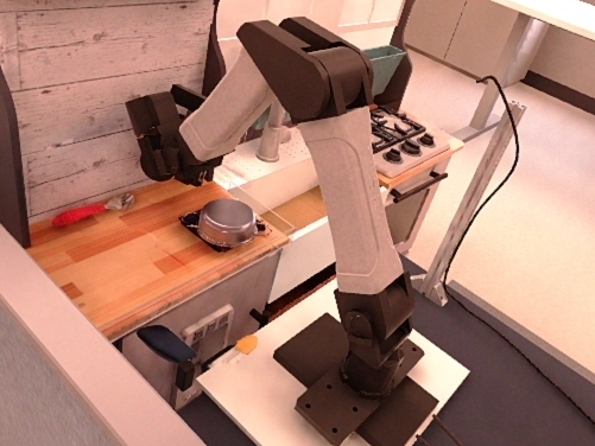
Compare the depth of the utensil at pixel x=87, y=210 and pixel x=546, y=275; which is closer to the camera?
a) pixel x=546, y=275 b) the utensil at pixel x=87, y=210
b)
Compare the depth of pixel x=355, y=103 and pixel x=314, y=323; which is closer to the camera?
a) pixel x=355, y=103 b) pixel x=314, y=323
a)
Compare the depth of pixel x=190, y=415 and the silver metal pot at pixel x=221, y=223; which is closer to the camera?
a) pixel x=190, y=415 b) the silver metal pot at pixel x=221, y=223
a)
Compare the depth of pixel x=258, y=125 and pixel x=305, y=83; which is closer to the camera?
a) pixel x=258, y=125 b) pixel x=305, y=83
b)
how far the silver metal pot at pixel x=221, y=223 from the utensil at pixel x=87, y=210
a) 20.8 cm b) 5.3 cm c) 10.5 cm
a)
what depth is pixel x=329, y=433 at
a) 22.2 cm b) 59.5 cm c) 36.4 cm d) 97.4 cm
b)
How far would I have to move to get from pixel x=329, y=433 to pixel x=546, y=275 in a straight line?
a) 159.4 cm b) 303.6 cm
a)
I want to know how far pixel x=314, y=323 is from pixel x=305, y=83.
a) 35.3 cm b) 18.2 cm
a)
